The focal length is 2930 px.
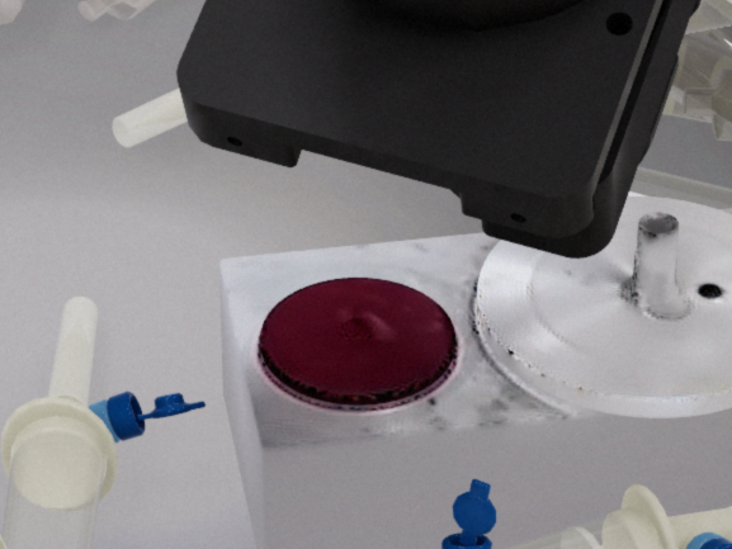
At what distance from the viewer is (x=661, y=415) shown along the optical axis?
0.446 metres

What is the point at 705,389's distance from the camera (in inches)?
17.56

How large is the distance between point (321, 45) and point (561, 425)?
69 mm

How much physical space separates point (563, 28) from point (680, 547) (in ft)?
0.260

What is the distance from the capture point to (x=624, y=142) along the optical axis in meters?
0.443

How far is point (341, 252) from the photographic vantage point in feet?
1.576

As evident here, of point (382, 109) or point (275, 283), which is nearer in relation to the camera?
point (382, 109)

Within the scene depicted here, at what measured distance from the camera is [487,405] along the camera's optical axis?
0.449 metres

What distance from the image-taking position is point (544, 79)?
43.3cm

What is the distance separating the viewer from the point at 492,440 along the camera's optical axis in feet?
1.468

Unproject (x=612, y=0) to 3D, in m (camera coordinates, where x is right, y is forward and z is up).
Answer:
(0.037, 0.438, 0.041)

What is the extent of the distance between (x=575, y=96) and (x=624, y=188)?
0.027 meters

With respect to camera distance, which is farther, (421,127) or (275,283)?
(275,283)

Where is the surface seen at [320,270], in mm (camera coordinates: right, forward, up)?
(-7, 476, 1)

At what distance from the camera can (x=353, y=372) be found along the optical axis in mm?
452

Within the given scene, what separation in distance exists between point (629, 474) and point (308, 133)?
0.249 ft
